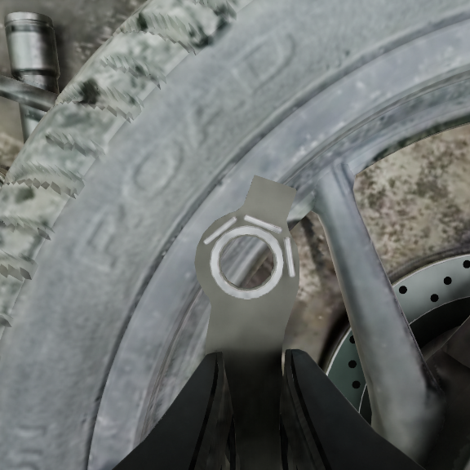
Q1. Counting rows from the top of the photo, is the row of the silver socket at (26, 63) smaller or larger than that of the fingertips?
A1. The row number is smaller for the silver socket at (26, 63).

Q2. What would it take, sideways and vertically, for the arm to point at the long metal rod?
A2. Go 111 mm left and 25 mm up.

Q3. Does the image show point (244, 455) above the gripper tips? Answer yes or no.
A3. No.

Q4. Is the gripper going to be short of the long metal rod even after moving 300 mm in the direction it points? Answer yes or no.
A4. No.

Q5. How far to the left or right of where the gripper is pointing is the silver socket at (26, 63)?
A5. I'd say 117 mm left.

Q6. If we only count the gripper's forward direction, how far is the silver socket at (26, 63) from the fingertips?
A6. About 207 mm, forward only.

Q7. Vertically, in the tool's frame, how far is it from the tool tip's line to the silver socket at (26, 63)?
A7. That's 40 mm up, gripper frame.

